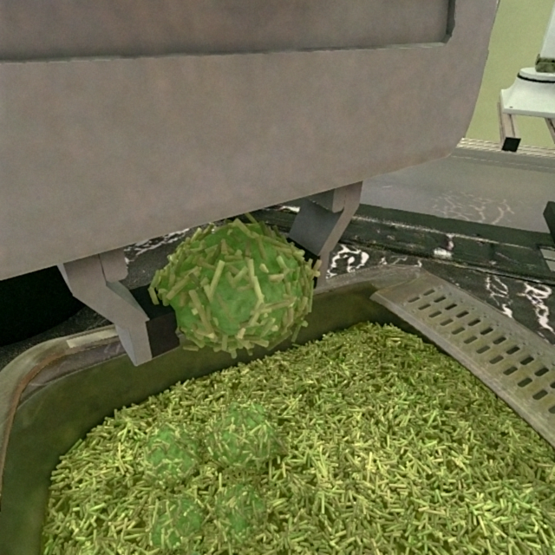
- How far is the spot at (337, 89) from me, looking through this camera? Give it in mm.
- I'd say 107 millimetres.
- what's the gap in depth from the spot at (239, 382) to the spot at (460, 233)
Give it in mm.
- About 248 millimetres.
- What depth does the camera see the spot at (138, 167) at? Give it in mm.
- Roughly 84 millimetres from the viewpoint.
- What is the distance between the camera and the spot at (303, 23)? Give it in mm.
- About 95 millimetres.
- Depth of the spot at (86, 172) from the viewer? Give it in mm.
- I'd estimate 79 millimetres.
